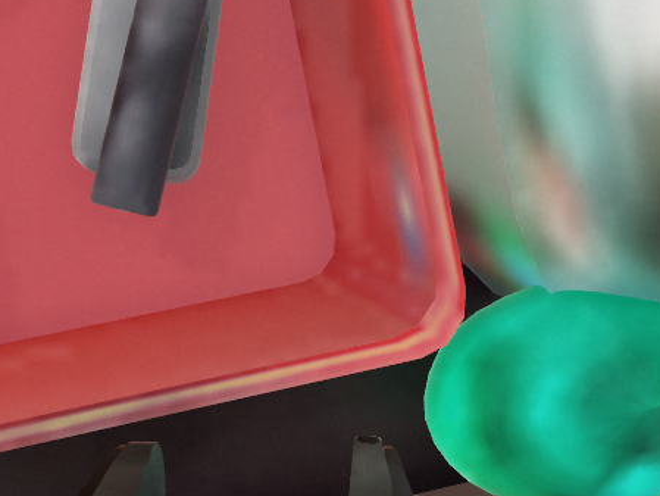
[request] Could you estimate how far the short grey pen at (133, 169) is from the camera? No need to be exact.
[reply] about 13 cm
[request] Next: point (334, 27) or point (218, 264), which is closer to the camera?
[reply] point (334, 27)
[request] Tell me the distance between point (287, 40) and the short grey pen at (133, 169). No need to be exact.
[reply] about 4 cm
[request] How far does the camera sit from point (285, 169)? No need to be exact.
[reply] about 16 cm
